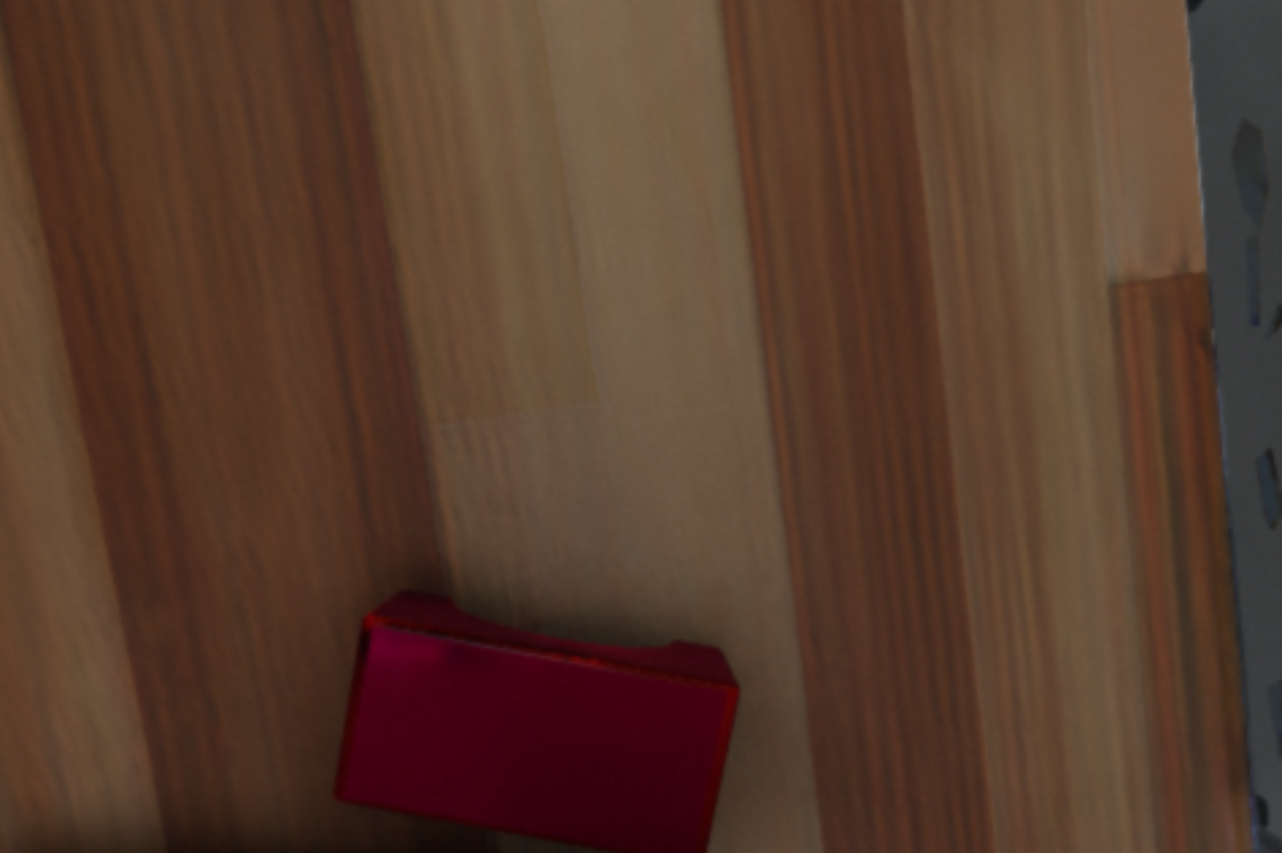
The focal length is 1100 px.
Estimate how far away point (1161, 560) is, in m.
0.197
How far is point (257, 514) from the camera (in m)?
0.196
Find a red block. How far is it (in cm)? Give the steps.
Pixel: (414, 735)
Edge pixels: (348, 691), (725, 761)
Apparent size = sqrt((725 - 348)^2 + (761 - 691)^2) = 383 px
Actual size ≈ 5.9 cm
Distance = focal length * actual size / apparent size = 1100 * 5.9 / 383 = 16.9 cm
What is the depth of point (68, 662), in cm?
19.9
